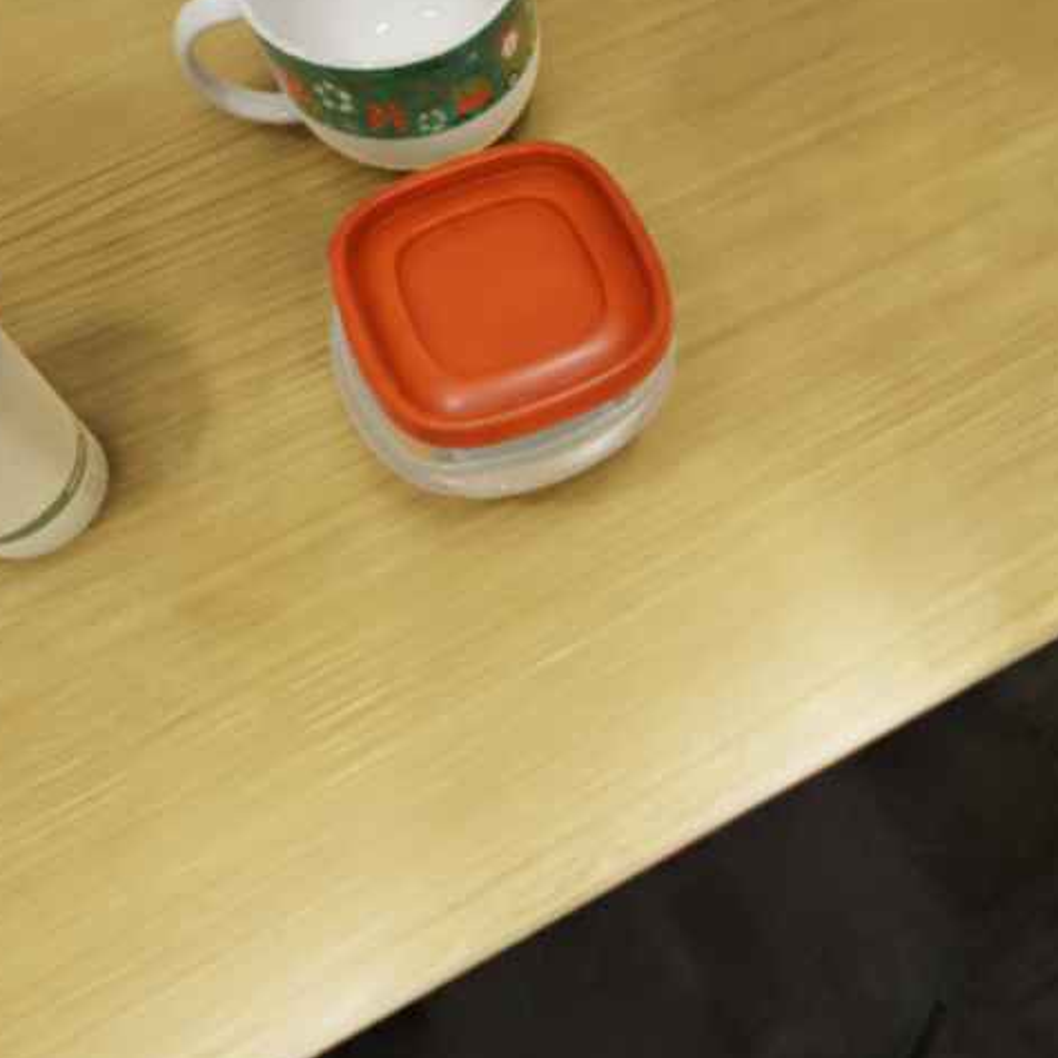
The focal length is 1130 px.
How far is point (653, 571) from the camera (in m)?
0.454
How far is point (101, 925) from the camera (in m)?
0.408
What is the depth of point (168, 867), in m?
0.415
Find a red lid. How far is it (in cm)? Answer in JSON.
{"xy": [482, 270], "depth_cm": 41.1}
